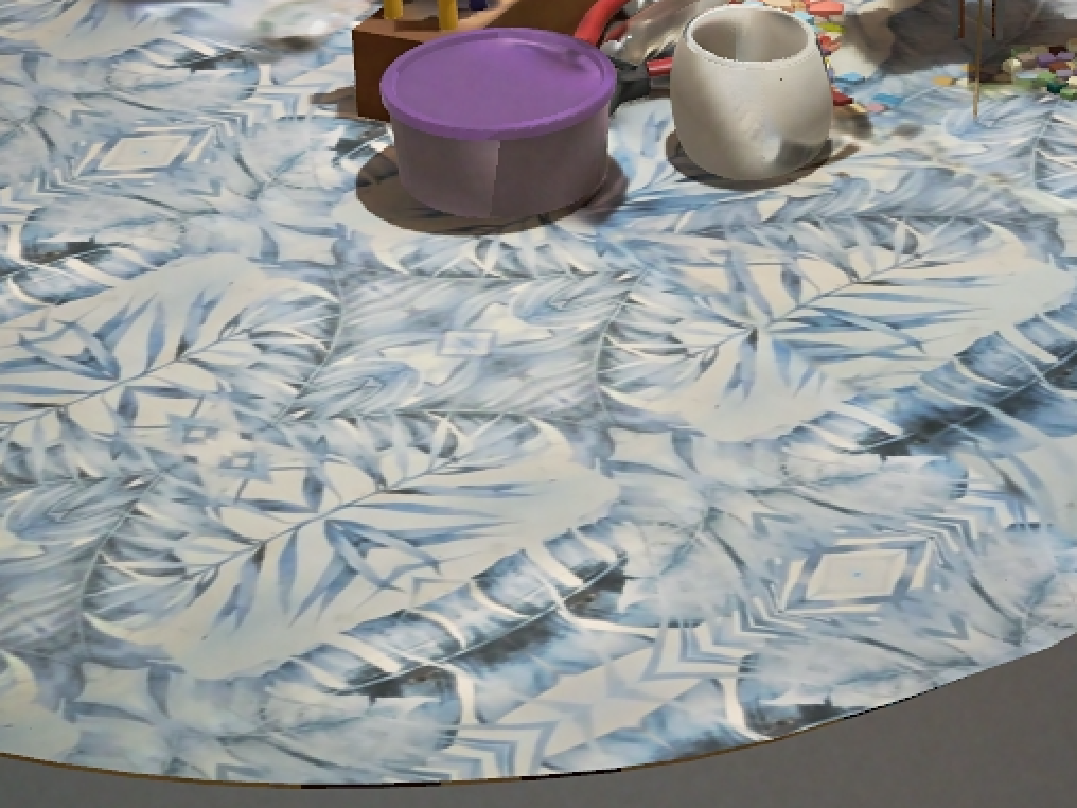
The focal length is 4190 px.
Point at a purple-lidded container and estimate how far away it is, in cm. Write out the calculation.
Location: (569, 168)
Endpoints: (398, 169), (606, 159)
Size in pixels = sqrt((606 - 398)^2 + (169 - 159)^2) = 208 px
Physical size ≈ 13.3 cm
Depth = focal length * physical size / size in pixels = 4190 * 13.3 / 208 = 267.9 cm
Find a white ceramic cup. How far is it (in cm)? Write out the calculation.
Location: (770, 68)
Endpoints: (669, 92), (830, 92)
Size in pixels = 830 - 669 = 161 px
Physical size ≈ 10.3 cm
Depth = focal length * physical size / size in pixels = 4190 * 10.3 / 161 = 268.1 cm
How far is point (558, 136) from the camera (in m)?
2.63
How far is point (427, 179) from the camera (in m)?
2.65
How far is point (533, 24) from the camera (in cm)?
281.1
